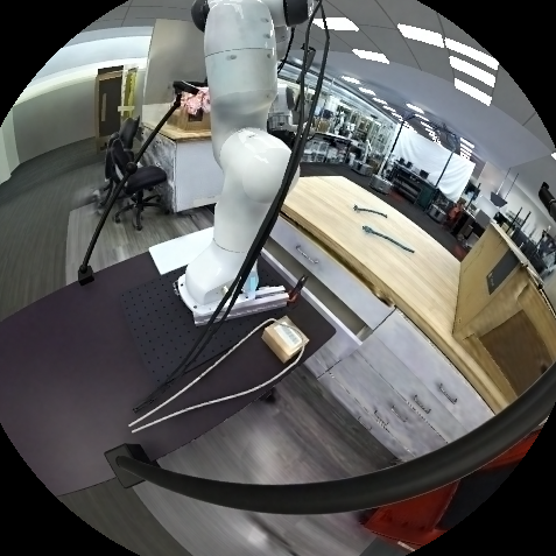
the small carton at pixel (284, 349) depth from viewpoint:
0.486 m
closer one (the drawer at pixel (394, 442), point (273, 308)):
point (273, 308)
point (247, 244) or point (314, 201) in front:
point (247, 244)
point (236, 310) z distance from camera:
0.528 m
